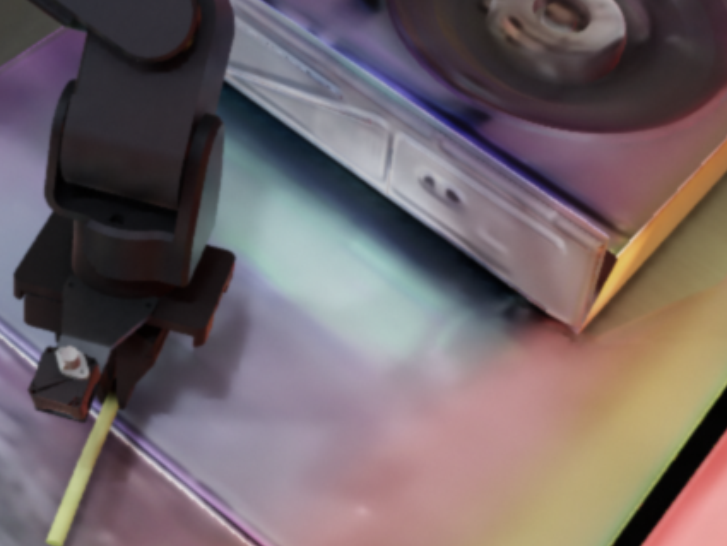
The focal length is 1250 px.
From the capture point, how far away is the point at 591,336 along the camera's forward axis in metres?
0.799

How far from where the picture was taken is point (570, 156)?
0.756 metres

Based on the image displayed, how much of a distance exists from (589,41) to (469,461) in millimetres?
292

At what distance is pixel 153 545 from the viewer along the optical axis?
0.667 m

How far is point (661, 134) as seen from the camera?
0.778 metres

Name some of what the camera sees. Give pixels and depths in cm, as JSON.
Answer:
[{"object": "long green vegetable stalk", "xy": [76, 483], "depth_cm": 66.1}]

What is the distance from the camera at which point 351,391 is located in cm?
74.5

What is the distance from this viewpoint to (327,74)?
771 mm

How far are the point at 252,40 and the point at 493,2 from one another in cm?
16.8

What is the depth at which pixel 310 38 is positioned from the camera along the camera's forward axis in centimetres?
77.0

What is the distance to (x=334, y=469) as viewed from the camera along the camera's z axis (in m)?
0.712

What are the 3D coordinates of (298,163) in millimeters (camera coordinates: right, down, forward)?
(-45, -74, 846)

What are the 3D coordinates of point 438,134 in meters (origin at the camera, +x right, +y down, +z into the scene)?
(0.044, -0.082, 0.740)
